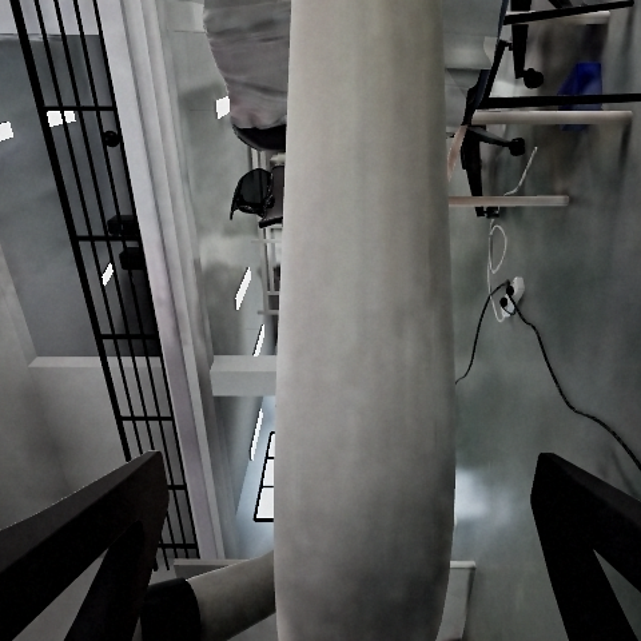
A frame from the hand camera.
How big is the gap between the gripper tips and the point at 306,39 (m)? About 0.092 m straight-line.
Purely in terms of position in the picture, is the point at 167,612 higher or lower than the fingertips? In the picture, the point at 167,612 appears lower than the fingertips.
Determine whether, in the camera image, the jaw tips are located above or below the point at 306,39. In the camera image, the jaw tips are below the point at 306,39.
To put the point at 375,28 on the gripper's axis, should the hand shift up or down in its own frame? The gripper should go up.
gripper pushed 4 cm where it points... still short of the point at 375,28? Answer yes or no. No
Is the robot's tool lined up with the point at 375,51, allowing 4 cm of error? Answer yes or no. No
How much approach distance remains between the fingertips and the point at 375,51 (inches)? Around 0.9 in forward.
